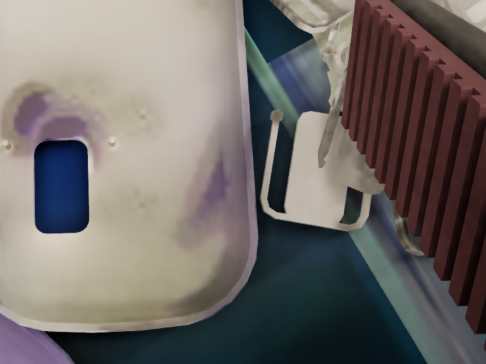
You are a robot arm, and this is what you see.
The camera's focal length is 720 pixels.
<question>Gripper needs to face the loose white clip at 315,204. What's the shift across and up/down (millimetres)?</question>
<answer>About 32 millimetres to the right and 30 millimetres down.</answer>
<question>In a straight line, how far is point 351,160 from the fingertips (millimetres)?</question>
<answer>Around 43 millimetres, I'd say.</answer>
<question>I need the approach-axis distance from the fingertips to the loose white clip at 315,204. I need it in millimetres.</question>
<answer>Something like 6 millimetres.</answer>
